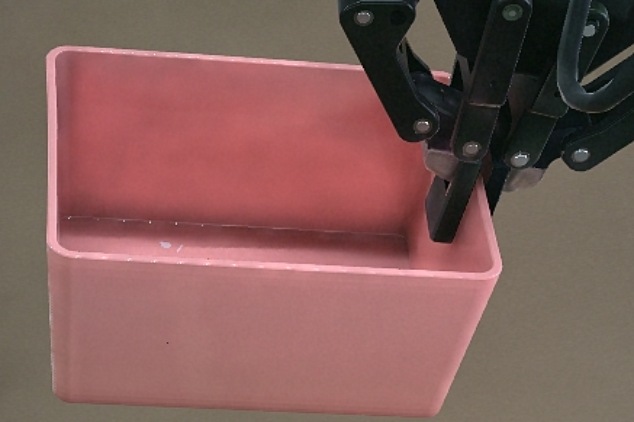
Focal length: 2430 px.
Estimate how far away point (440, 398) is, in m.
0.80
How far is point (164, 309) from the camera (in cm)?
75.8
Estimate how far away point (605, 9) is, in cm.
74.8
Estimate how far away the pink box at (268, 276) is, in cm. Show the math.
True span: about 12.3 cm
Edge pixels: (263, 411), (278, 59)
Span in the image = sqrt((278 - 263)^2 + (411 - 59)^2) = 352 px
Depth = focal length * true span / span in the image = 2430 * 12.3 / 352 = 84.9 cm
